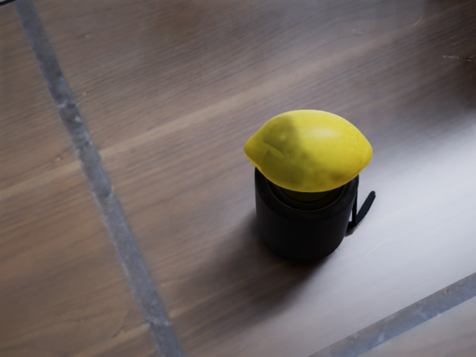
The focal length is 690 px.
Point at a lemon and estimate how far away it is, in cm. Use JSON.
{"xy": [299, 152], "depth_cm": 47.4}
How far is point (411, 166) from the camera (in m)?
0.64
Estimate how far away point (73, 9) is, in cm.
73.4
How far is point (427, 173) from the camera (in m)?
0.63
